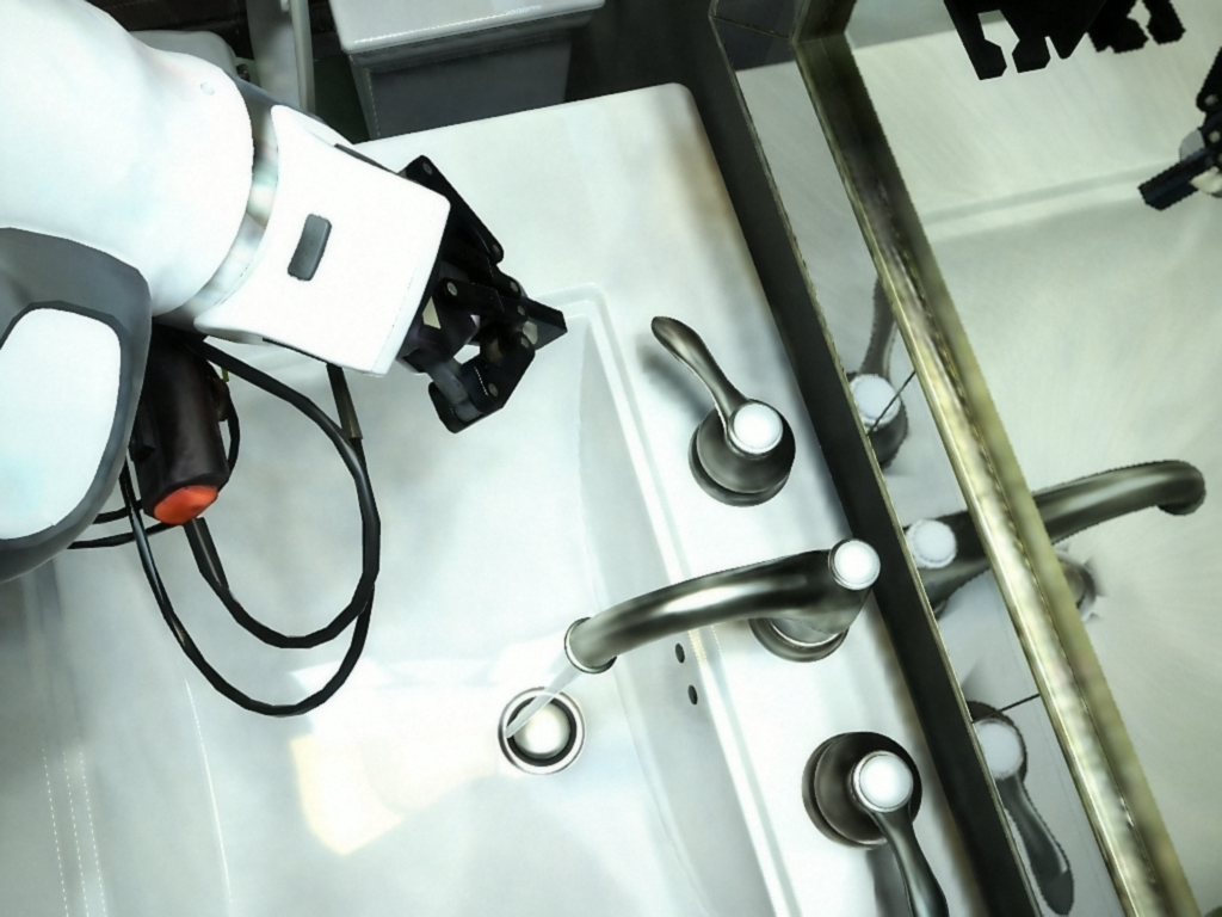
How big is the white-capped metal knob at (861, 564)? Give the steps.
True size ≈ 2.8 cm
Edges: (828, 564), (880, 564)
Size in pixels = 880 − 828 = 52 px
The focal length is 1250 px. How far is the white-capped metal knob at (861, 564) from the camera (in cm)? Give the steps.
Distance = focal length × true size / size in pixels = 1250 × 2.8 / 52 = 67.3 cm
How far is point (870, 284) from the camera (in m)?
0.60
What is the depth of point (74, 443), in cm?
36.0
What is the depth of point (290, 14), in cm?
107.3
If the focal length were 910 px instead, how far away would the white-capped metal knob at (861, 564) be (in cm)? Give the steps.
Distance = focal length × true size / size in pixels = 910 × 2.8 / 52 = 49.0 cm
